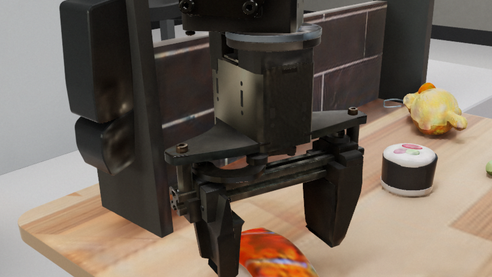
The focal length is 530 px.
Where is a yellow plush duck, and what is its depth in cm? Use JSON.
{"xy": [444, 116], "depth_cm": 45.1}
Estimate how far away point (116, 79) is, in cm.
27.9
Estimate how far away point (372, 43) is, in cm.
52.9
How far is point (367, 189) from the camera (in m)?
0.377
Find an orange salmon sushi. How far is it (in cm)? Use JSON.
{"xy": [277, 271], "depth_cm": 25.3}
